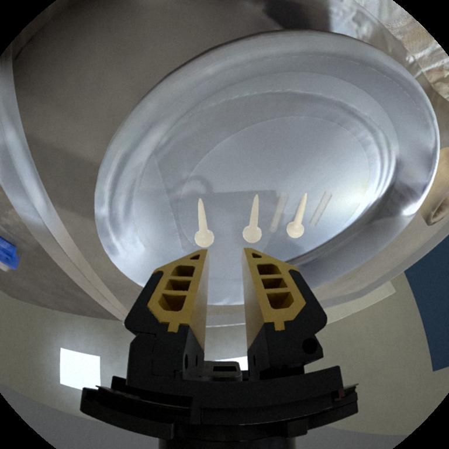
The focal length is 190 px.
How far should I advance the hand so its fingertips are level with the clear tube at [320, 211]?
1.6 inches
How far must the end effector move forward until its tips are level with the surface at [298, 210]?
1.6 inches
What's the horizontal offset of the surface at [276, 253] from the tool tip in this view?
Right by 2.3 inches
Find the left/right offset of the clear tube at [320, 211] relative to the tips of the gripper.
Right by 3.2 inches
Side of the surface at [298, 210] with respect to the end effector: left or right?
Right
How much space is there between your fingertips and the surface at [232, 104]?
3.5 inches
